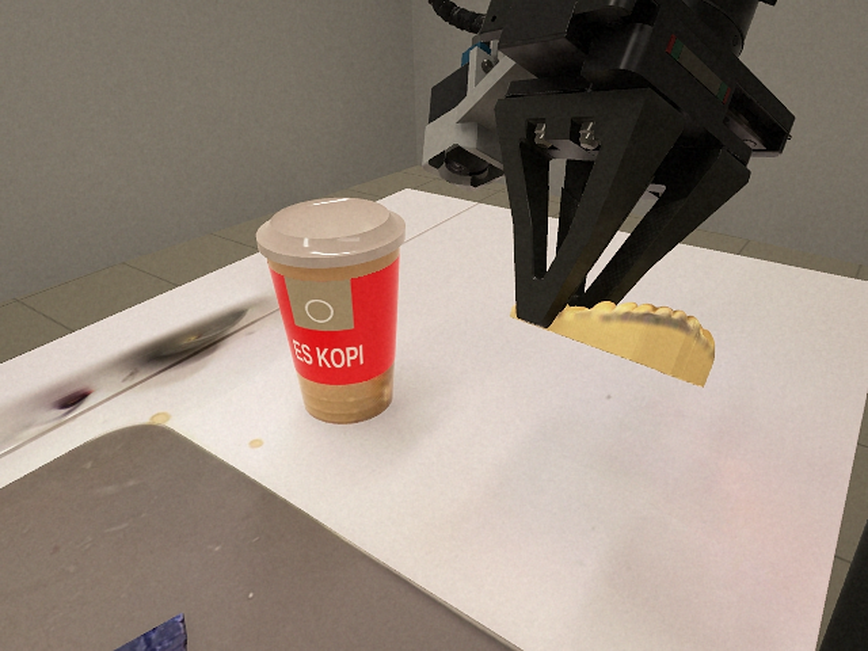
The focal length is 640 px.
### How wide is the yellow denture arch, for grasping purposes, in centimetres?
1.8

### Whats the length of the yellow denture arch
In centimetres, please.
4.6

### How far back from the lens is the yellow denture arch, in centimetres?
19.4

